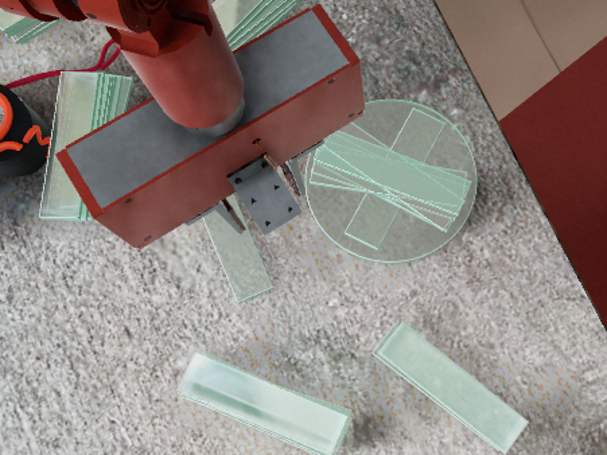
**Question:** Can you tell how far the point at (591, 90) is from the camera in cm?
**Answer:** Around 118.8 cm.

**Question:** Which is farther out, the point at (543, 119) or the point at (303, 154)?
**Answer:** The point at (543, 119).

**Question:** Of the point at (50, 15) and the point at (600, 97), which sits deeper in the scene?
**Answer:** The point at (600, 97).

**Question:** how far between the point at (543, 119) and the point at (591, 90)
[cm]
**Answer:** Around 9.2 cm.

**Question:** how much further is the point at (547, 98) than the point at (334, 70) from the cam
[cm]
**Answer:** Around 75.5 cm.

